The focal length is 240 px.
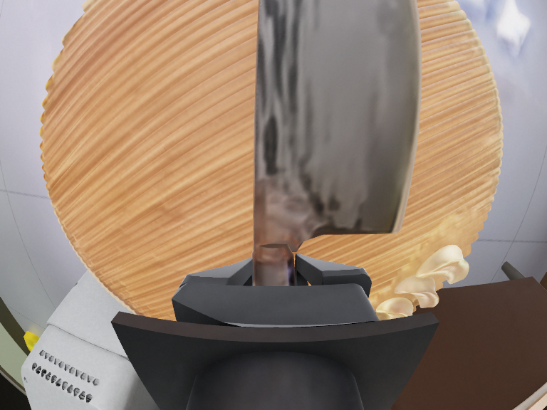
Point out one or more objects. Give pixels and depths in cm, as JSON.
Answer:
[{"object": "dumpling", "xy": [451, 256], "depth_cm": 17.7}]

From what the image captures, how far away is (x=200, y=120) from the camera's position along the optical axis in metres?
0.152

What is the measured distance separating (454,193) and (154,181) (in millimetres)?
251

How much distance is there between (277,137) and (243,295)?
82 millimetres

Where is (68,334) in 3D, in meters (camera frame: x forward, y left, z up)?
(0.270, 0.352, -0.222)

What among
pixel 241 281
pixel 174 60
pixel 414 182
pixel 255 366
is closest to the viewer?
pixel 255 366

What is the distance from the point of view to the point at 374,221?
14.7cm

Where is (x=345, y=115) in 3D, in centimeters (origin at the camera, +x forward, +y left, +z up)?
(12.2, -3.9, 4.8)

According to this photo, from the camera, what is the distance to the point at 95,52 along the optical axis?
0.123 m

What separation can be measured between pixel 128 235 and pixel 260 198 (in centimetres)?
13.8

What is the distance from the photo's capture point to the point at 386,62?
0.110 m

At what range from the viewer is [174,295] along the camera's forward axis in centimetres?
7.7

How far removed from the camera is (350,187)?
5.41 inches

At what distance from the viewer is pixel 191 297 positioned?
0.255 feet

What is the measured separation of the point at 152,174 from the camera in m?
0.168

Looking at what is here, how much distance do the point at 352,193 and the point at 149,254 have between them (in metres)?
0.179

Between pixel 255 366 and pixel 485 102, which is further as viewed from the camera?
pixel 485 102

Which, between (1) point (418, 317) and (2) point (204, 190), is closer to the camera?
(1) point (418, 317)
